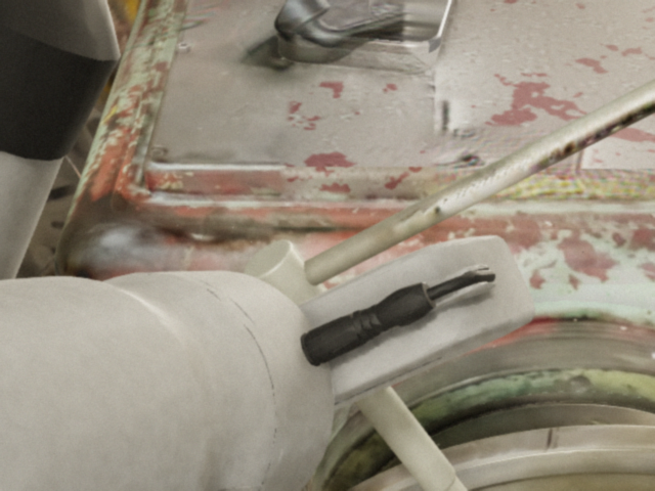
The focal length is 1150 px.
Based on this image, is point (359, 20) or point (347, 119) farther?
point (359, 20)

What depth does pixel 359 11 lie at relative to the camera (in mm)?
843

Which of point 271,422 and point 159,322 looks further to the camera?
point 271,422

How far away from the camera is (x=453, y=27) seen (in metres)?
0.880

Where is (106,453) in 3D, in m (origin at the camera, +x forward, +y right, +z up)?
(0.267, -0.051, -0.048)

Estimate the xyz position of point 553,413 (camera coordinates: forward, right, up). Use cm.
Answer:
(68.8, 13.4, -10.0)

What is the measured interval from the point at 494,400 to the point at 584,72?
10.28 inches

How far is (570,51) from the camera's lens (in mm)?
847

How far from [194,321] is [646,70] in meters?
0.575

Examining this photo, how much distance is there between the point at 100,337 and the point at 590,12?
696 millimetres

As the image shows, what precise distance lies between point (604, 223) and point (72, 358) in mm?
514

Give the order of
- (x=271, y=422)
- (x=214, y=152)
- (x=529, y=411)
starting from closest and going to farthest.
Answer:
(x=271, y=422)
(x=529, y=411)
(x=214, y=152)

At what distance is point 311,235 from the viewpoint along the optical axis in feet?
2.379

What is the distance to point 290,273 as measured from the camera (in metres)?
0.480

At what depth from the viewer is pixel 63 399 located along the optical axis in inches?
10.25

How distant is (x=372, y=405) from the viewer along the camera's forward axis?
1.690 ft

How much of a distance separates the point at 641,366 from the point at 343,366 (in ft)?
1.164

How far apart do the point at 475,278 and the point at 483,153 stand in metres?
0.382

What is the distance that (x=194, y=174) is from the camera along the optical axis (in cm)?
72.8

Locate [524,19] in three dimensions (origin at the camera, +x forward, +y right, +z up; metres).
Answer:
(0.888, 0.152, 0.174)

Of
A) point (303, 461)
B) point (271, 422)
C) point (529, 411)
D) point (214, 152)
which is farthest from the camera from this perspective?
point (214, 152)

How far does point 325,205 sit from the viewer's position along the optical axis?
0.735m

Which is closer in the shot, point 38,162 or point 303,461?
point 38,162
